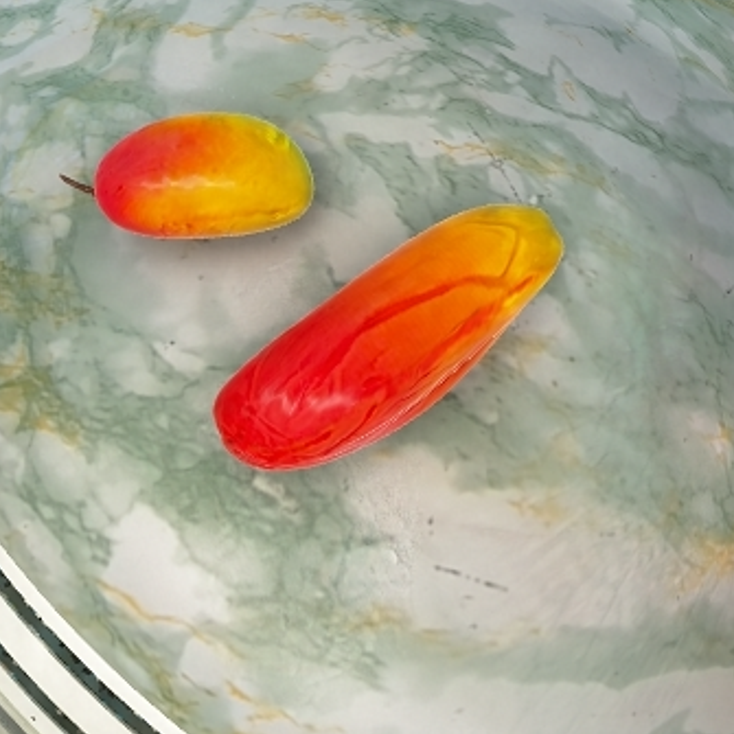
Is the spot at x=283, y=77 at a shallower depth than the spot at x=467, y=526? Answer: No
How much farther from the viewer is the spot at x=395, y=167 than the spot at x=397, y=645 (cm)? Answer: 3.3
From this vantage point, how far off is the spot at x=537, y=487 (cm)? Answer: 17.2
